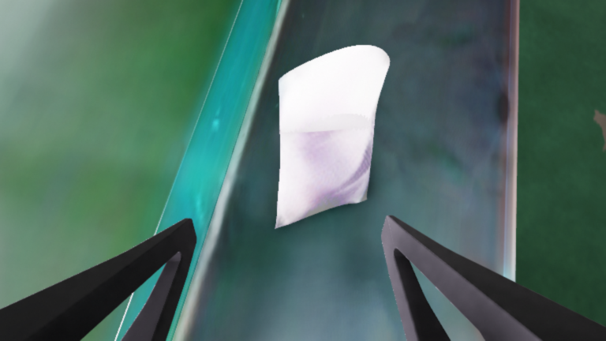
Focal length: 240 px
Question: Checking: how far is the spot at pixel [590, 100] from my camera right now? (in meters)
Answer: Depth: 1.156 meters.

Question: Compute the depth of the spot at pixel [406, 202] in camera coordinates. (in meters)
Answer: 0.249 meters from the camera.

Question: ok so the white curled sheet at [319, 129] and the spot at pixel [561, 81], which one is further away from the camera in this shot
Answer: The spot at pixel [561, 81], by depth.

Question: Which is the more faraway one, the spot at pixel [469, 95] or the spot at pixel [533, 217]?
Answer: The spot at pixel [533, 217] is the farther one.

